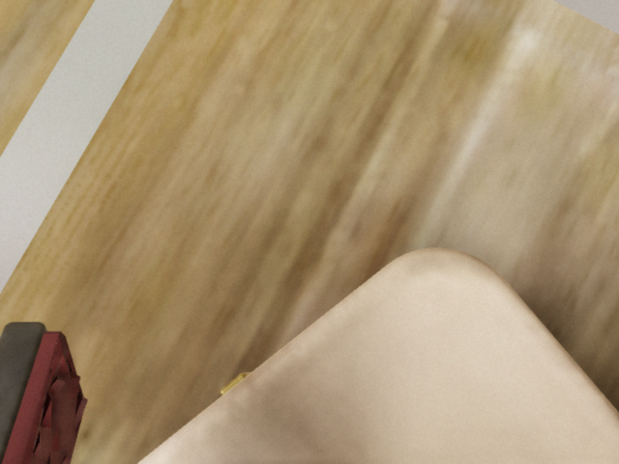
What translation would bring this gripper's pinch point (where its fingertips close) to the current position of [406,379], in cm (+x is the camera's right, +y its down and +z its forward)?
(0.4, 0.5, 1.9)

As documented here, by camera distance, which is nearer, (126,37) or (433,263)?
(433,263)

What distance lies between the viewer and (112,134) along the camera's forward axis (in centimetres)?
19.6

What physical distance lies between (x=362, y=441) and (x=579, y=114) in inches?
4.00

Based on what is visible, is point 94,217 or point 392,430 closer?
point 392,430

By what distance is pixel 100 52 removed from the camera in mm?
199

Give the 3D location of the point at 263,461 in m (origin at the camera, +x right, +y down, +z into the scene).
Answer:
(-0.007, 0.037, 0.134)

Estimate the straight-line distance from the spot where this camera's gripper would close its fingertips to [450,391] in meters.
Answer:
0.023

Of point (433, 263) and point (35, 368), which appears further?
point (433, 263)

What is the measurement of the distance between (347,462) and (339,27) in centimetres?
10.7

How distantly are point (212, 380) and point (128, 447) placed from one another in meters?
0.023

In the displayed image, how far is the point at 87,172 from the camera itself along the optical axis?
0.194m

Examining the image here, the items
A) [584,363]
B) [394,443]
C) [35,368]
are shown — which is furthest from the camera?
[584,363]

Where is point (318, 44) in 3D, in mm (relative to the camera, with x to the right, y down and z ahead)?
(2, -44, 198)

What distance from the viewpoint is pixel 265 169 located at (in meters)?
0.193

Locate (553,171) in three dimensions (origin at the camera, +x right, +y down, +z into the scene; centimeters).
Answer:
(5.6, -1.4, 19.2)

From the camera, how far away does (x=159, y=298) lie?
7.45 inches

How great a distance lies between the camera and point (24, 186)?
194mm

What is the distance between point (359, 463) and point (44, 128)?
0.112 m

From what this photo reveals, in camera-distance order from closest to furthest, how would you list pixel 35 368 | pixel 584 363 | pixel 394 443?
pixel 35 368
pixel 394 443
pixel 584 363

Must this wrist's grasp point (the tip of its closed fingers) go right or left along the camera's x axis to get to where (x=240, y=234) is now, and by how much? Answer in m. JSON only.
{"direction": "left", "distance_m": 0.027}

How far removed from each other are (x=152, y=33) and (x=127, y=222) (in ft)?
0.150

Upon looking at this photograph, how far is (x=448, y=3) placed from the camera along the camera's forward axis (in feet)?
0.652

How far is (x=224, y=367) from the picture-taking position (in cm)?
18.7

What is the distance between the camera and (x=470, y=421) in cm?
13.4

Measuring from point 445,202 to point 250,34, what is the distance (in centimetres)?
6.1
